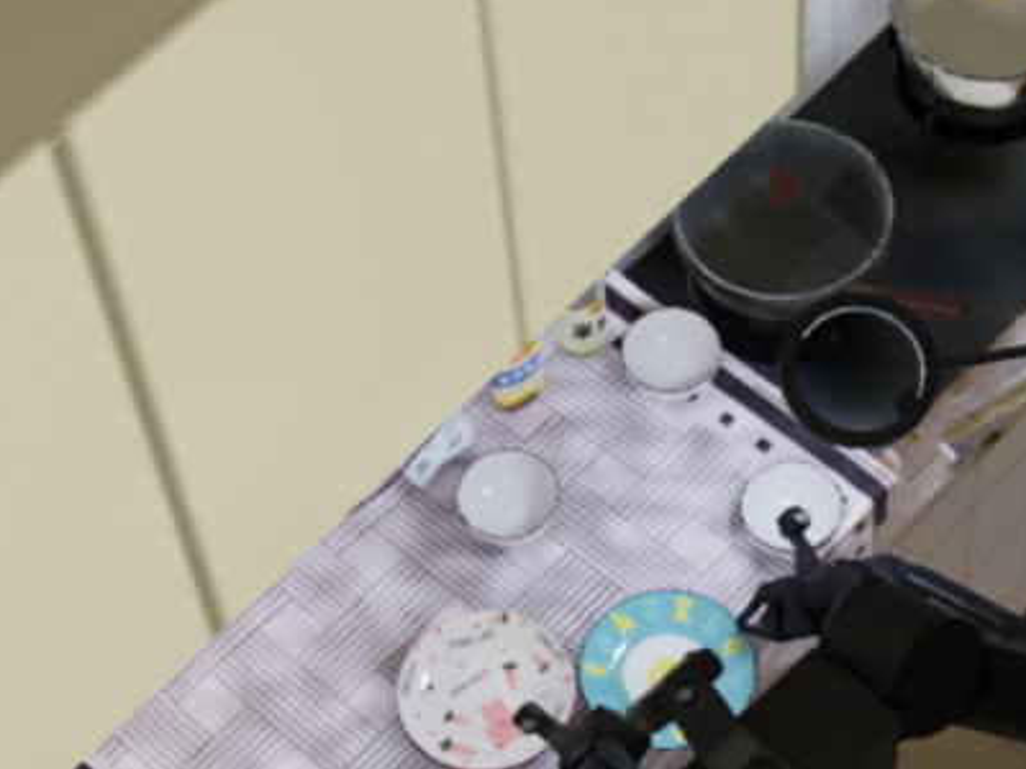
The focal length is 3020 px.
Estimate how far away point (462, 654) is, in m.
3.35
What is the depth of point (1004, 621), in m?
3.10
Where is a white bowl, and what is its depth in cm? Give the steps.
Location: (514, 513)
Endpoints: (456, 497), (558, 497)
Size in the image = 558 - 456 = 102 px
Real size ≈ 11.6 cm
Depth = focal length × real size / size in the image = 3020 × 11.6 / 102 = 343.5 cm
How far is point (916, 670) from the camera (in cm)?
273.6
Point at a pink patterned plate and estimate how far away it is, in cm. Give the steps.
Location: (519, 654)
Endpoints: (395, 690), (573, 690)
Size in the image = 573 - 395 = 178 px
Real size ≈ 19.7 cm
Depth = focal length × real size / size in the image = 3020 × 19.7 / 178 = 334.2 cm
